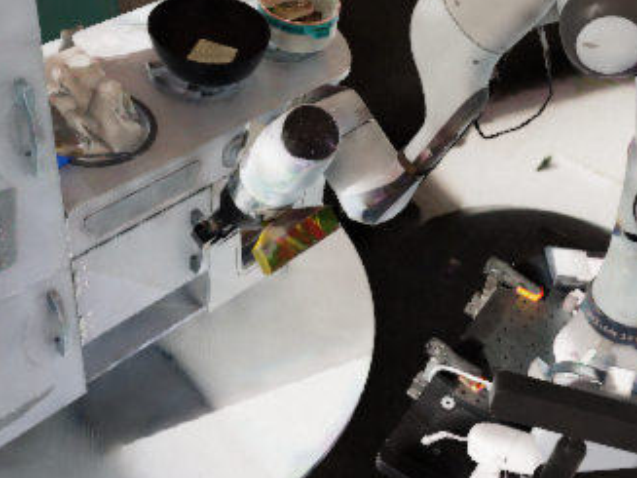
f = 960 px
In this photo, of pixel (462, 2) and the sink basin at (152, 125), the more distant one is the sink basin at (152, 125).
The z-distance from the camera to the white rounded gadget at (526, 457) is 133 centimeters.
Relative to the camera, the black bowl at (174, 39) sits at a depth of 147 centimeters.
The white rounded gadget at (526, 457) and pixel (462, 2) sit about 65 centimeters from each other.
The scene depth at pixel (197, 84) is 140 centimeters.
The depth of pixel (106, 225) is 134 centimeters.
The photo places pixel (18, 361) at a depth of 137 centimeters.
